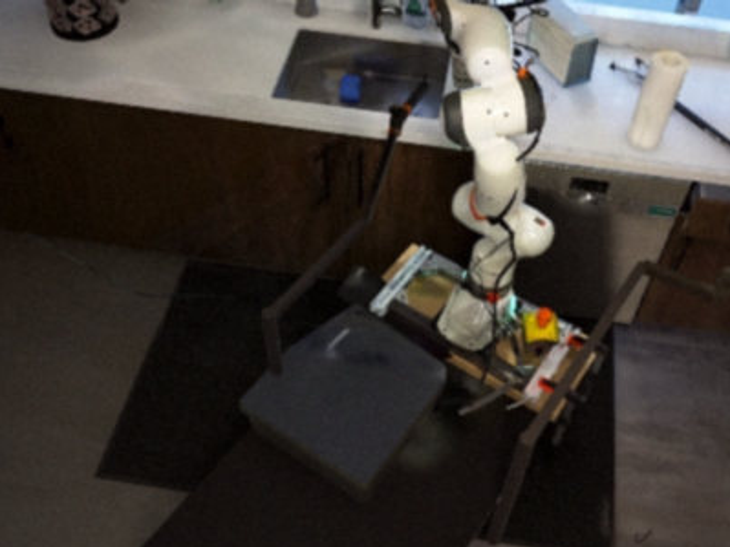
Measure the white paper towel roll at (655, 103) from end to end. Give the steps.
Real size ≈ 29.6 cm
Endpoints: (639, 148), (674, 51)
Size in the image = sqrt((674 - 639)^2 + (148 - 51)^2) = 103 px
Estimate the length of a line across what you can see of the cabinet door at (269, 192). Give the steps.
Real size ≈ 47.0 cm
Endpoints: (219, 194), (349, 191)
Size in the image = sqrt((349 - 219)^2 + (194 - 191)^2) = 130 px
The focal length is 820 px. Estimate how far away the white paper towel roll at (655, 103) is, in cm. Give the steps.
Depth = focal length * real size / size in the image = 820 * 29.6 / 103 = 235.7 cm
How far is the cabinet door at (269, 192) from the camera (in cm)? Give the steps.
Depth = focal length * real size / size in the image = 820 * 47.0 / 130 = 296.5 cm
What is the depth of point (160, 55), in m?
2.660
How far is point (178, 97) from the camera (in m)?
2.532
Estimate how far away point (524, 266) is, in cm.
285.7
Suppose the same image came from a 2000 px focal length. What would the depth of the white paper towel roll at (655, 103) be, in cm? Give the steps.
Depth = focal length * real size / size in the image = 2000 * 29.6 / 103 = 574.8 cm
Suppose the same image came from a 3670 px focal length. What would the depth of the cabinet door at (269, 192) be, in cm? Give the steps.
Depth = focal length * real size / size in the image = 3670 * 47.0 / 130 = 1326.8 cm
